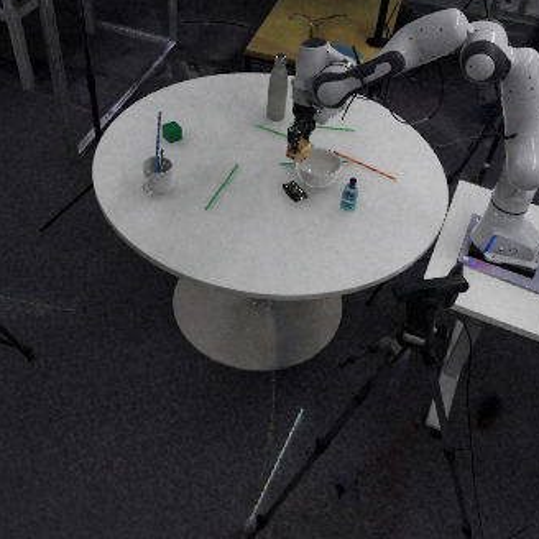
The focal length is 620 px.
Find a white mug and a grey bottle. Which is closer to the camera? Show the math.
White mug: pixel (153, 179), depth ≈ 186.3 cm
Grey bottle: pixel (273, 96), depth ≈ 222.0 cm
Comparison: 186.3 < 222.0
Closer to the camera: white mug
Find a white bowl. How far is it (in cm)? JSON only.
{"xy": [327, 161], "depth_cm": 208.7}
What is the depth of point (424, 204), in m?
2.06
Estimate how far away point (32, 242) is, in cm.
270.7
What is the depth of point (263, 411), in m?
2.26
